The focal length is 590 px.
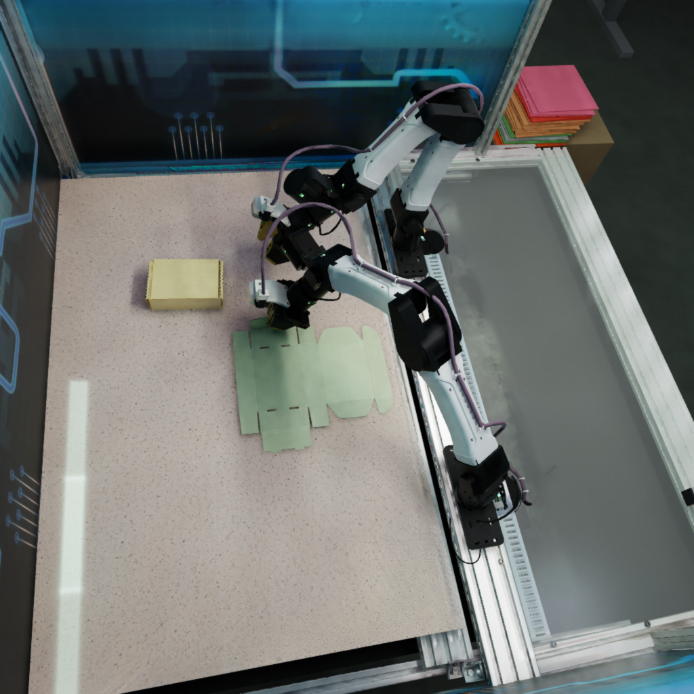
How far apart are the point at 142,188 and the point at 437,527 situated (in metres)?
1.023

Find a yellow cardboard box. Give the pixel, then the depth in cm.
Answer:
(179,282), 126.5 cm

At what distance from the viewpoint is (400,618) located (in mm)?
1040

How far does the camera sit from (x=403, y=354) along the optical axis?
3.170 feet

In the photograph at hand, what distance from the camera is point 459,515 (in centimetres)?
112.1

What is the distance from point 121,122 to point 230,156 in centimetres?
26.6

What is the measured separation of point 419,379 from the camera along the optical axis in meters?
1.271

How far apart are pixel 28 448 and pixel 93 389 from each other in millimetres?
172

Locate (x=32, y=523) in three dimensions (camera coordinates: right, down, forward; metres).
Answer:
(-0.540, 0.304, 1.023)

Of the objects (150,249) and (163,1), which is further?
(150,249)

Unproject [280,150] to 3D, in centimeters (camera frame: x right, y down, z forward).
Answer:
(-17.0, -50.4, 152.6)

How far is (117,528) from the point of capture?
41.49 inches

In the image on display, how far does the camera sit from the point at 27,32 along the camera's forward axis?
45.42 inches

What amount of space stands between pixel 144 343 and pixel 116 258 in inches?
9.01

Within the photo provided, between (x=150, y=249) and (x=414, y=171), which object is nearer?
(x=414, y=171)

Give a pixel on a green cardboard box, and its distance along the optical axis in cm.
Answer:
[352, 387], 124.0 cm

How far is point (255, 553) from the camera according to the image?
106.3 centimetres

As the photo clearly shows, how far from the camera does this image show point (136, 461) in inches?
43.89

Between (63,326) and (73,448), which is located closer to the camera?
(73,448)
